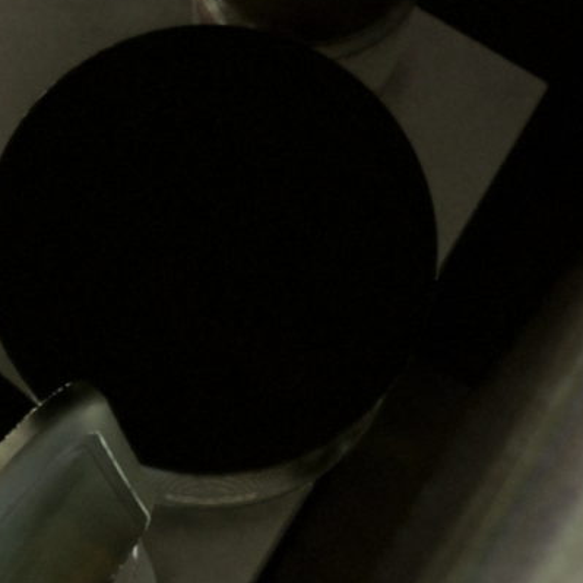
depth of point 143,295
Answer:
86.8 centimetres
What's the range from the camera to point 0,338?
Answer:
86.2 centimetres
How far does point 298,300 lie from the point of view of this shot?
Answer:
87.0 centimetres
Where along the depth axis is point 433,316, counting from the camera?
Answer:
171.2 centimetres
Tell me how far it is between point 143,295 and point 0,338.
Answer:
5.0 centimetres
What's the distance to point 29,326 from the camera position?
Answer:
86.5 centimetres
